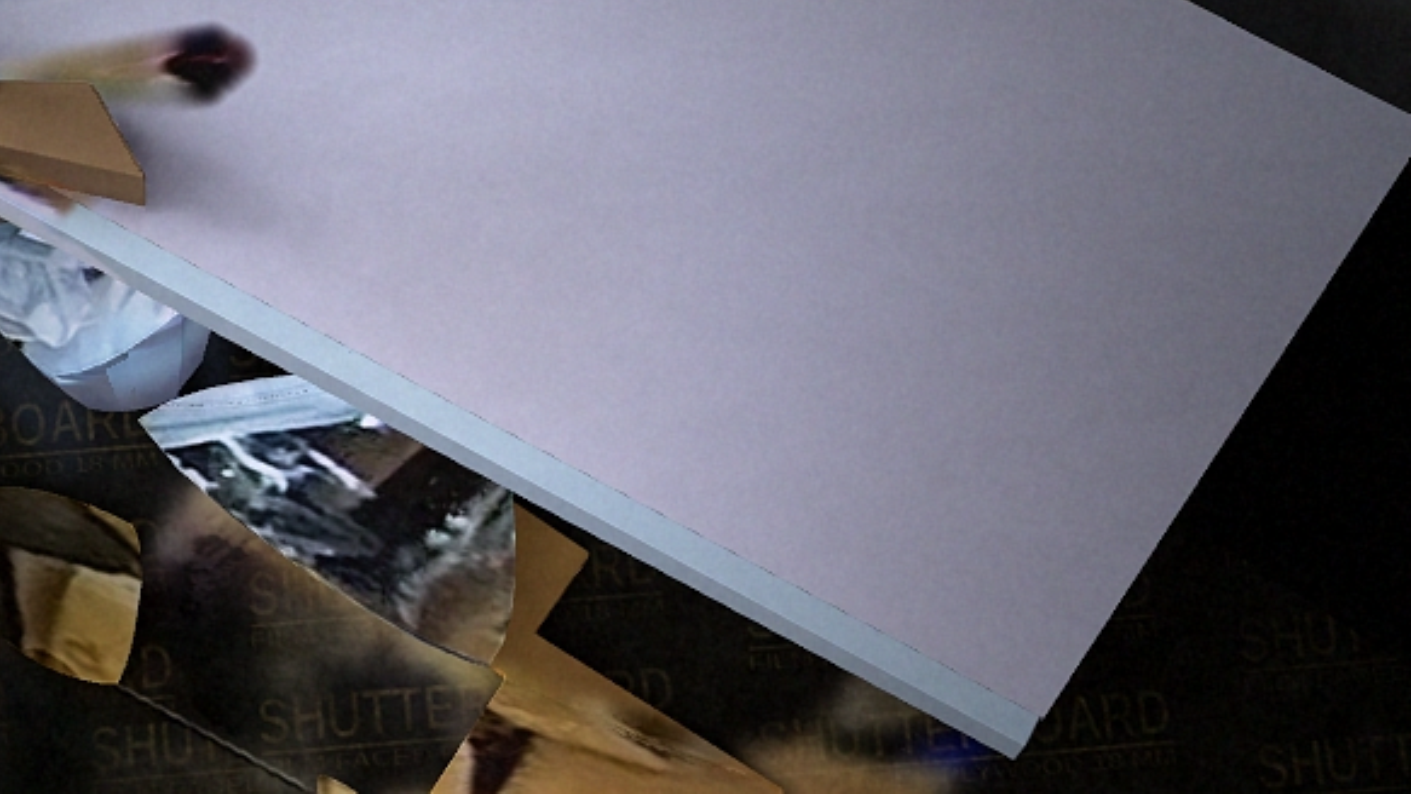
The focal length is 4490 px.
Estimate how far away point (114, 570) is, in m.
3.189
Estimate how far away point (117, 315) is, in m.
3.063
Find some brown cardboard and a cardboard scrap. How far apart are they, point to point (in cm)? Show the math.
Brown cardboard: pixel (59, 117), depth ≈ 281.5 cm
Cardboard scrap: pixel (71, 550), depth ≈ 319.2 cm
Difference across the image ≈ 29.7 cm
Depth difference = 319.2 - 281.5 = 37.7 cm
Distance = √(difference across the image² + depth difference²) = √(29.7² + 37.7²) = 48.0 cm
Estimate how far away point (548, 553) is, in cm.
322.4
